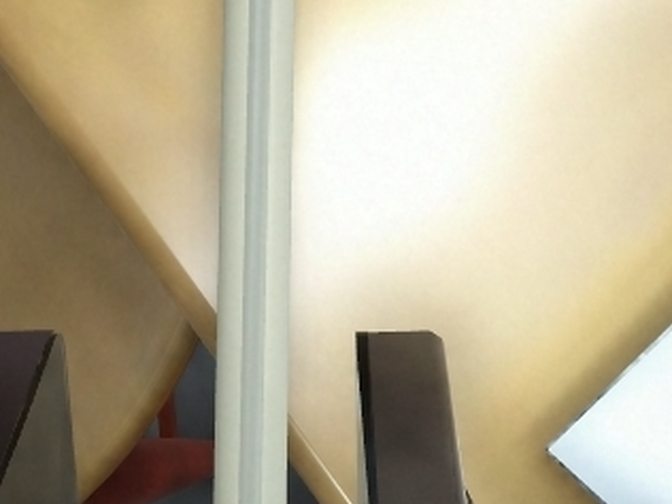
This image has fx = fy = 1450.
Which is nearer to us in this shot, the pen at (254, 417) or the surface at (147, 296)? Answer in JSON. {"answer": "pen at (254, 417)"}
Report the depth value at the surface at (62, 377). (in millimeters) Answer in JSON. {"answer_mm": 118}
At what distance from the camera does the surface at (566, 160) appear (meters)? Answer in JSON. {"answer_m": 0.169}
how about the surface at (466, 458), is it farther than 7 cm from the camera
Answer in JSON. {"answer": true}
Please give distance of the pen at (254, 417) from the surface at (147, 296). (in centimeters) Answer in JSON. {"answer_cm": 32.2}
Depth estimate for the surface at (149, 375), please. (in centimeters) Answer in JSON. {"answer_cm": 47.7}
